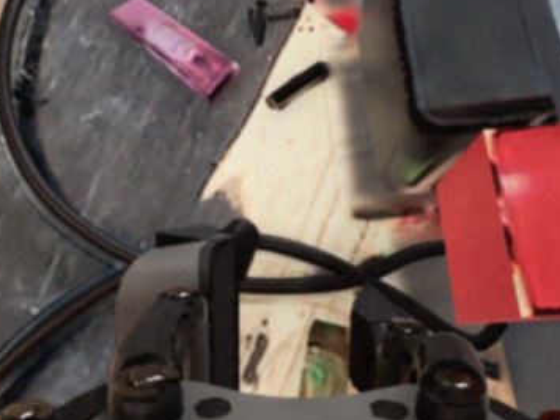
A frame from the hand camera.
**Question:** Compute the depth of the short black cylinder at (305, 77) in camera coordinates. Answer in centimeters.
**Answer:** About 23.1 cm.

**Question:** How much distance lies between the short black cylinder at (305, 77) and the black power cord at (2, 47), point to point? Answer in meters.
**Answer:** About 0.134 m.

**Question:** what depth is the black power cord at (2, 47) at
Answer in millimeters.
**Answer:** About 222 mm.

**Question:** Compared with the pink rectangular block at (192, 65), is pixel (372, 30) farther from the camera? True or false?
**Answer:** False.

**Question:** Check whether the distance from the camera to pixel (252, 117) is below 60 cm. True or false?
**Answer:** True.

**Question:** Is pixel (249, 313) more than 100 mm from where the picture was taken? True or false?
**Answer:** True.

